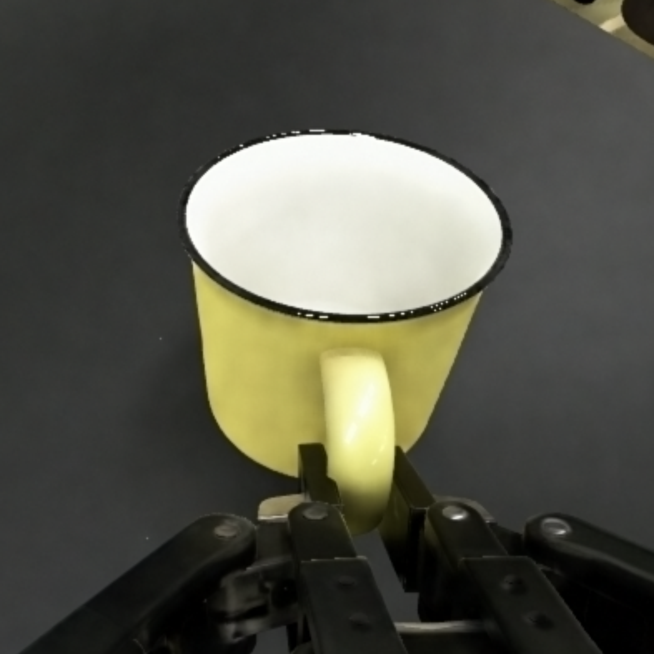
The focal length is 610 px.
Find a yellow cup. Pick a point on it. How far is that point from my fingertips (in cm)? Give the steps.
Where the fingertips would meet: at (346, 478), depth ≈ 17.2 cm
Yellow cup: at (358, 361), depth ≈ 15.3 cm
Forward = object depth − fingertip depth = 15.3 − 17.2 = -1.9 cm
Right of the fingertips ≈ 0.0 cm
Down from the fingertips ≈ -3.2 cm
Distance = √(forward² + right² + down²) = √((-1.9)² + 0.0² + (-3.2)²) = 3.7 cm
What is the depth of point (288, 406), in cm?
18.2
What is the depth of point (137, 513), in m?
0.244
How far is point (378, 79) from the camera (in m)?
0.333
